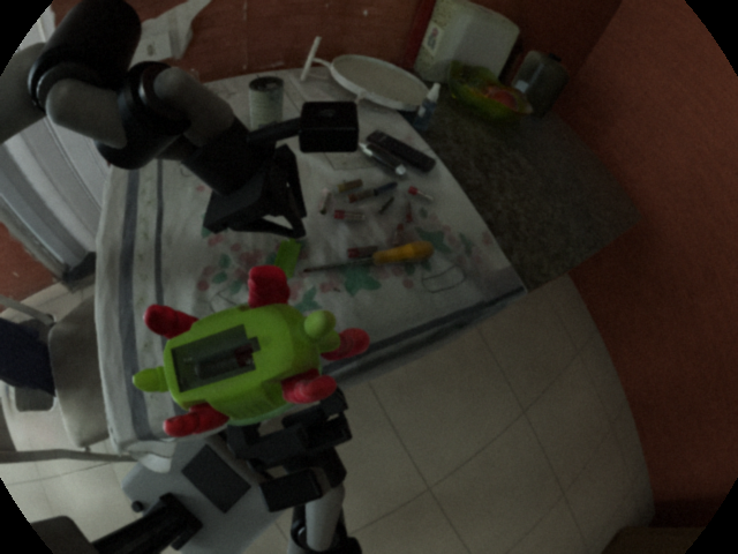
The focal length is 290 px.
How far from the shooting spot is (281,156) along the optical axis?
9.09 inches

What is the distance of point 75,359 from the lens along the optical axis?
19.49 inches

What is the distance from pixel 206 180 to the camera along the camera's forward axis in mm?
191

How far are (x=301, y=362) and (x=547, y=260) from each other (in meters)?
0.557

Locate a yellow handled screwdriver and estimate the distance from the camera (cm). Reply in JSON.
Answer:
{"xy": [411, 251], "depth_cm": 42.3}

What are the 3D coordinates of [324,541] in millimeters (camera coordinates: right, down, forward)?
(-42, 251, 191)

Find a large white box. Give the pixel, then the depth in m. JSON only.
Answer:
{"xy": [468, 43], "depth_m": 0.681}

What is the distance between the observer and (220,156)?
0.176 meters

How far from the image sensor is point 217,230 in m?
0.213

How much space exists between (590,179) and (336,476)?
45.83 inches

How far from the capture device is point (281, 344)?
0.545 ft

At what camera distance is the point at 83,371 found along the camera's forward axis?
1.615 ft

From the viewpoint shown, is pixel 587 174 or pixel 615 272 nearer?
pixel 587 174

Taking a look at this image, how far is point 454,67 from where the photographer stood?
742mm

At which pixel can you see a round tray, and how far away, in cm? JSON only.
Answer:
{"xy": [356, 69], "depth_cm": 67.0}

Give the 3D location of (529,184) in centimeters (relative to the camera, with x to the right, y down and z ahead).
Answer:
(41.9, -24.2, 64.7)

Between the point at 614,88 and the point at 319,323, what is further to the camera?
the point at 614,88

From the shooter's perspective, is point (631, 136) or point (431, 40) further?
point (631, 136)

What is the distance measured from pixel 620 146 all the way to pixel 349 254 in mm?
1759

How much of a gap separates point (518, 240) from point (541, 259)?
0.065 metres
